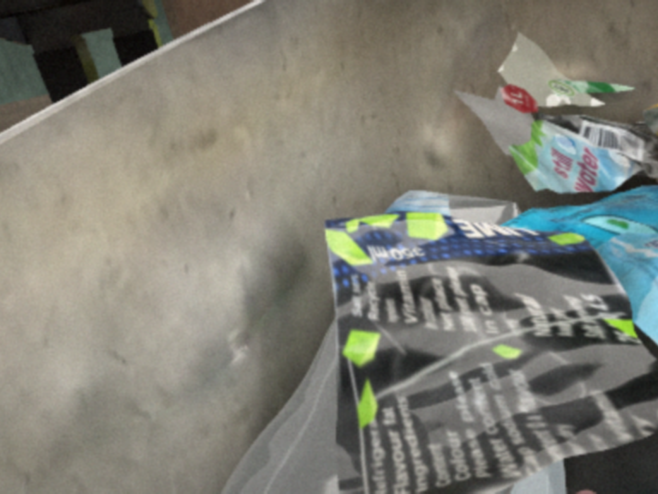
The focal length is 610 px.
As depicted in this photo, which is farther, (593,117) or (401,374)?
(593,117)

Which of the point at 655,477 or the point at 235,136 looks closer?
the point at 655,477

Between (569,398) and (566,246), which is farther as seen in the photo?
(566,246)

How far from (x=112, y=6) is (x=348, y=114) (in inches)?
24.19

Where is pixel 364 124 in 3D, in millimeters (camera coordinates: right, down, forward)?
(15, -52, 256)

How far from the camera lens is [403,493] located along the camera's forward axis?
0.410 ft

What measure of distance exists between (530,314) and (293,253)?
9.8cm

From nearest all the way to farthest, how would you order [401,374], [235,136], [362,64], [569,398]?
1. [569,398]
2. [401,374]
3. [235,136]
4. [362,64]

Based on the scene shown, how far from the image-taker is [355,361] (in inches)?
6.32

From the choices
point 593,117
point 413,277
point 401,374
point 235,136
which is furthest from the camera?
point 593,117

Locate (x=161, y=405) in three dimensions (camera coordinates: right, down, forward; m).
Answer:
(-0.045, 0.043, 0.167)

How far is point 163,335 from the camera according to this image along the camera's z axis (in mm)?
178

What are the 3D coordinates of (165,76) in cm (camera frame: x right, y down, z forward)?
(-5.3, -5.5, 20.0)

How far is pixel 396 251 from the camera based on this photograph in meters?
0.188

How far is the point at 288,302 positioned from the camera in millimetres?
219

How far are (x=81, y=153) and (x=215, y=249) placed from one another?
51mm

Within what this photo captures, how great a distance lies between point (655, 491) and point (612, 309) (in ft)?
0.211

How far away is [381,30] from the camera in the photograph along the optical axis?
26.1cm

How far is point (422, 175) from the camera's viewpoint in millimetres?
268

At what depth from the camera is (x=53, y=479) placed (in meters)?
0.132

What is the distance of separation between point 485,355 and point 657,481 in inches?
3.03

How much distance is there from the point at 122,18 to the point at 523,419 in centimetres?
76.2

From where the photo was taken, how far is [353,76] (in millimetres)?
254
